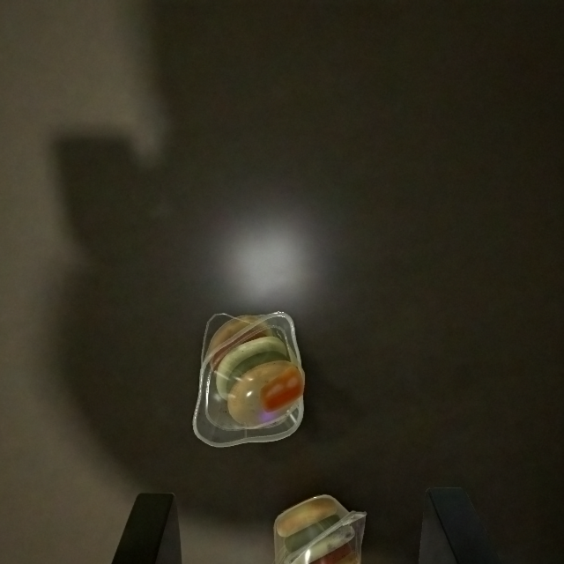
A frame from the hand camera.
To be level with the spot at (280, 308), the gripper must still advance 7.2 cm.
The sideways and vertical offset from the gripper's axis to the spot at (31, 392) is 9.5 cm left and 1.4 cm down.
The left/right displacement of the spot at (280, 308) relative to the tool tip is 0.4 cm left.
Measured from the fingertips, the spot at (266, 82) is 11.4 cm away.
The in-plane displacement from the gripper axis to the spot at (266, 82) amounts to 0.9 cm left and 9.0 cm up.
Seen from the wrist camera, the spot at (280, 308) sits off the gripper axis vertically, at 1.9 cm up.
